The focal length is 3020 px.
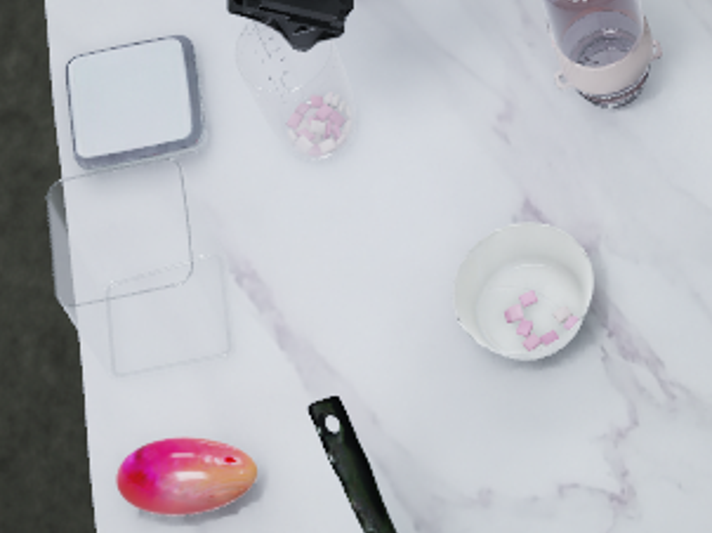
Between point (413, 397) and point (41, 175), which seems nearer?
point (413, 397)

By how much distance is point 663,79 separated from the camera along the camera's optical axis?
2.667m

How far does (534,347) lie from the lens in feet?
8.451

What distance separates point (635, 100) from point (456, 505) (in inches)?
15.87

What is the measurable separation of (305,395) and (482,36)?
1.220 feet

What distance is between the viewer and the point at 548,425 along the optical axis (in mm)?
2553

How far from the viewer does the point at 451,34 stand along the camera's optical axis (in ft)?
8.949

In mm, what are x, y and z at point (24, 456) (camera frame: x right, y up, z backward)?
(-375, -215, -3427)

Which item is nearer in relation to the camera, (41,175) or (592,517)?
(592,517)

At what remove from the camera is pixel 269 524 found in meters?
2.566

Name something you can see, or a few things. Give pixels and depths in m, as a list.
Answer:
- clear holder (140,310): 2.516 m
- small white bowl (550,270): 2.610 m

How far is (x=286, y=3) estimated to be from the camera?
2.423m

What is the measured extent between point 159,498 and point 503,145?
1.449 ft

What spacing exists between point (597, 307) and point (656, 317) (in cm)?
5.2

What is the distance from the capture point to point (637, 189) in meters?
2.627

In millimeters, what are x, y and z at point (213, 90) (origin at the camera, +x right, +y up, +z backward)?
(-130, 160, -2753)

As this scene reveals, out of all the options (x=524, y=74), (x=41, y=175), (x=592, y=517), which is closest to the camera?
(x=592, y=517)

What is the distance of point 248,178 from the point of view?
270.8 cm
